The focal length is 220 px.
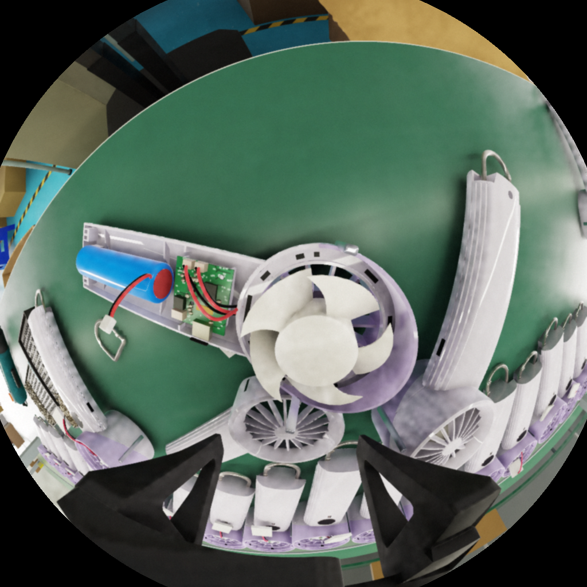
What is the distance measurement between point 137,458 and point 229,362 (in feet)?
0.456

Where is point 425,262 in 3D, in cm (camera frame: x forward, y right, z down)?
(10.3, 7.0, -1.6)

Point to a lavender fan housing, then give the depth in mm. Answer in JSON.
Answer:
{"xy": [287, 324], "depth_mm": 64}

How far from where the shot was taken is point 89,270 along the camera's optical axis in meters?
0.080

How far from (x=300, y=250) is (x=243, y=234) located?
3.7 cm

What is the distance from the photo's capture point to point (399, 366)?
6.8 centimetres

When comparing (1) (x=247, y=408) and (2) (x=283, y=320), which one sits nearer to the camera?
(2) (x=283, y=320)

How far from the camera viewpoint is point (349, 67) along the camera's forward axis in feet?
0.238

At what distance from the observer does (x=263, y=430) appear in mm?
106

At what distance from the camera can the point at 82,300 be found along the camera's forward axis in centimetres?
10.9

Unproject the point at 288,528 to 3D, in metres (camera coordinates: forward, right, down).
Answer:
(0.149, -0.006, 0.271)

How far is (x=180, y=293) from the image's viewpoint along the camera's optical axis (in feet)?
0.290

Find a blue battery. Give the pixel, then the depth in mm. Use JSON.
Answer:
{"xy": [155, 281], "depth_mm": 79}

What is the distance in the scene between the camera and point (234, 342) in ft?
0.303

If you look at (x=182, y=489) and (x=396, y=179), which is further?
(x=182, y=489)

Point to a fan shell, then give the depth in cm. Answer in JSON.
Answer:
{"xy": [442, 411], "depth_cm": 7.3}

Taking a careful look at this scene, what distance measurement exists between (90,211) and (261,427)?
6.74 inches

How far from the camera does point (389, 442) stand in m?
0.090

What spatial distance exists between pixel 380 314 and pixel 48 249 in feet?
0.798

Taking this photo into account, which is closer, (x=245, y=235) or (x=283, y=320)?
(x=283, y=320)
